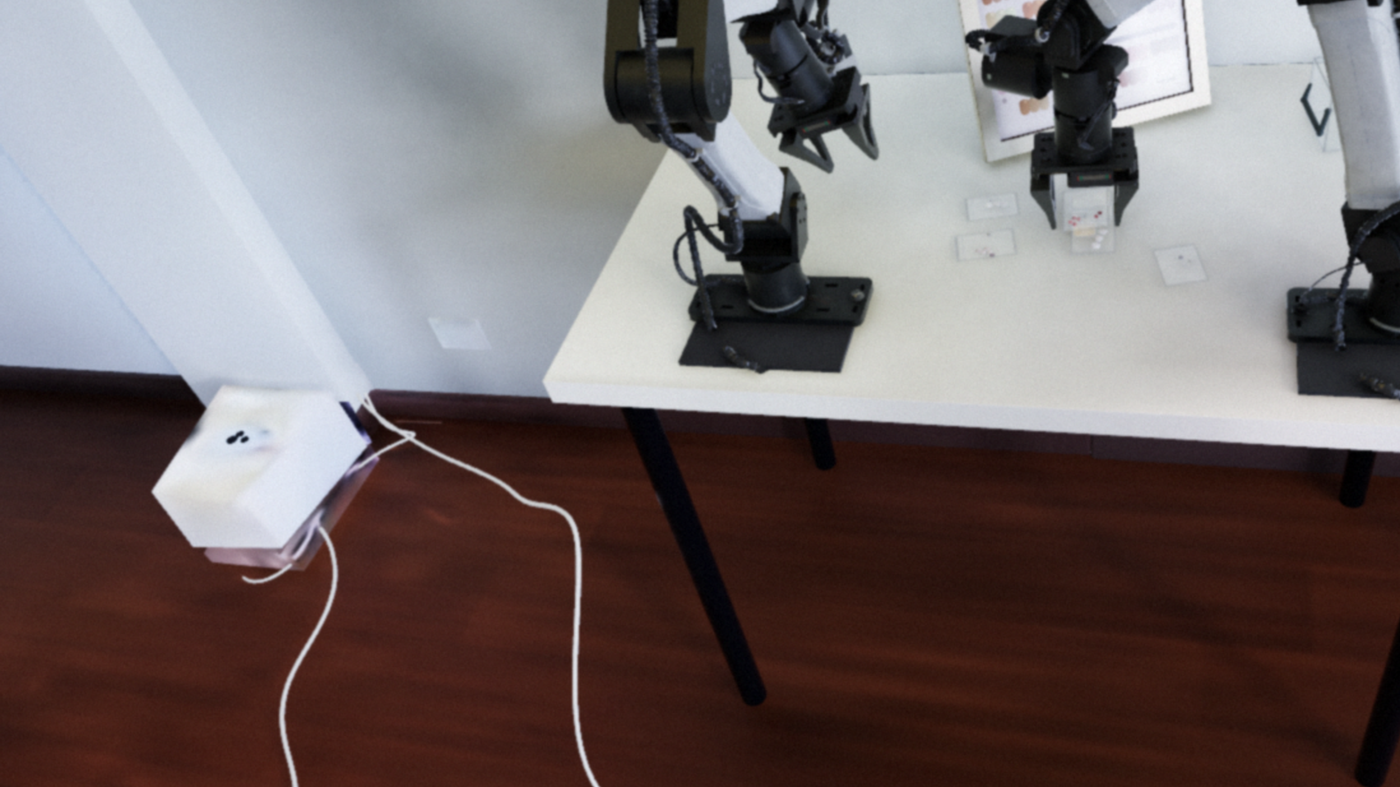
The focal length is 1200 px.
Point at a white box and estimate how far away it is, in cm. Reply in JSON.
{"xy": [264, 480], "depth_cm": 213.7}
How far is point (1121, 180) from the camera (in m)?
1.225
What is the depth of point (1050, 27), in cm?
109.4
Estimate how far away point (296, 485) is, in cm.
219.0
